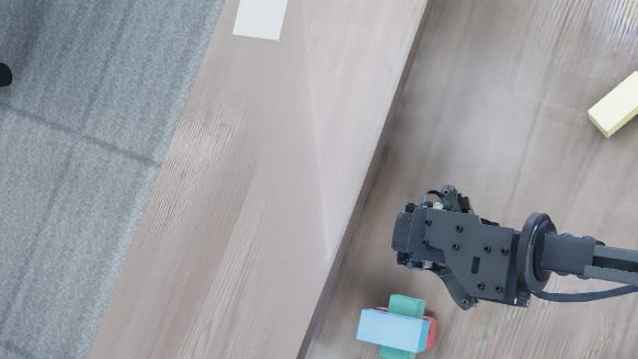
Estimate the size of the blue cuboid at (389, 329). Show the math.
Actual size: about 6.4 cm
Endpoints: (359, 323), (427, 338)
Apparent size = sqrt((427 - 359)^2 + (338 - 323)^2) = 70 px
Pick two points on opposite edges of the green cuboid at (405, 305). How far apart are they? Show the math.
Actual size: about 3.5 cm
Endpoints: (389, 302), (424, 310)
Apparent size = sqrt((424 - 389)^2 + (310 - 302)^2) = 36 px
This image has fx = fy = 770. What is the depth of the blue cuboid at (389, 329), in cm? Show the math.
Distance = focal length * actual size / apparent size = 770 * 6.4 / 70 = 70.4 cm
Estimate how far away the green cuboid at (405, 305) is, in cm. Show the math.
Distance = focal length * actual size / apparent size = 770 * 3.5 / 36 = 74.9 cm
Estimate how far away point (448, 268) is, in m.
0.517
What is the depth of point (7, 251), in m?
1.792
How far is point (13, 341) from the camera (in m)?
1.751
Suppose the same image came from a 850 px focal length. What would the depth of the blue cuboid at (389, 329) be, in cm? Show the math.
Distance = focal length * actual size / apparent size = 850 * 6.4 / 70 = 77.7 cm
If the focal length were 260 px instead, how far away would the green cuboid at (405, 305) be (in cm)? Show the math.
Distance = focal length * actual size / apparent size = 260 * 3.5 / 36 = 25.3 cm
